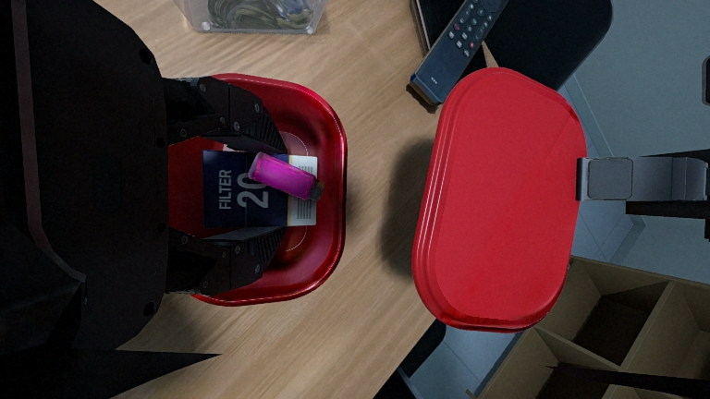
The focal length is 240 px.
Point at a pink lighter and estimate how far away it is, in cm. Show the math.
Pixel: (284, 182)
Opposite edges: (252, 163), (322, 191)
Size in the image = sqrt((322 - 252)**2 + (191 - 163)**2) = 75 px
Actual size ~ 5.5 cm
Distance = focal length * actual size / size in the image = 240 * 5.5 / 75 = 17.6 cm
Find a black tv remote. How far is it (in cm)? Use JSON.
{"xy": [440, 82], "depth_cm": 24.8}
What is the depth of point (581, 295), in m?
1.425
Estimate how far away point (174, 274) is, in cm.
9.5
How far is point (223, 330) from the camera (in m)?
0.216
